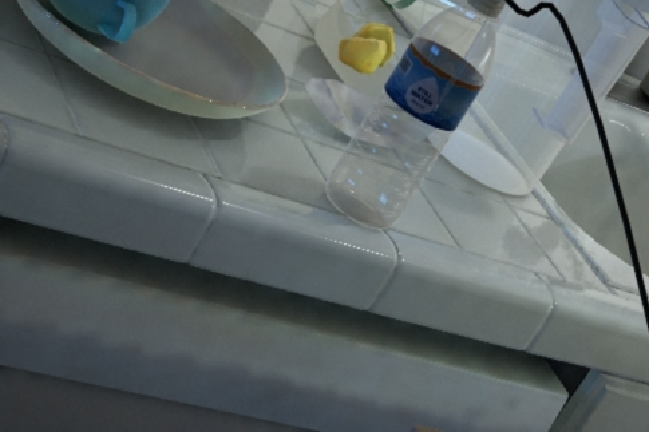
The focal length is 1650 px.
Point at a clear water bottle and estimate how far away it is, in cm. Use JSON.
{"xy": [408, 95], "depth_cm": 118.5}
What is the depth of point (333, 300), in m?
1.202
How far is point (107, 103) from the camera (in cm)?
116.5
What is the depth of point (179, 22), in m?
1.350
